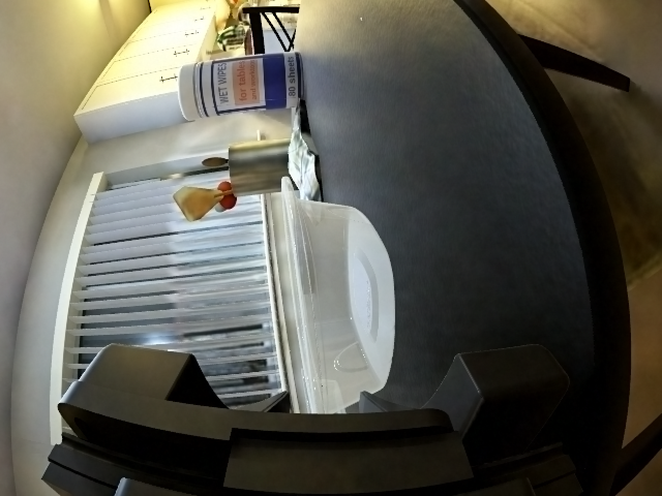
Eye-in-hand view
- depth reading for the white checked cloth near (x=310, y=184): 41 cm
- the black chair near (x=258, y=33) depth from viewpoint: 111 cm
- range to the brown wooden spatula near (x=198, y=209): 70 cm
- distance between the white checked cloth near (x=310, y=184) and the black chair near (x=258, y=33): 112 cm
- the point at (x=280, y=176)-the clear lunchbox near (x=350, y=247) closer to camera: the clear lunchbox near (x=350, y=247)
- the point at (x=528, y=86) distance from viewpoint: 6 cm
- the point at (x=502, y=47) distance from viewpoint: 7 cm
- the point at (x=196, y=471) camera range: 3 cm
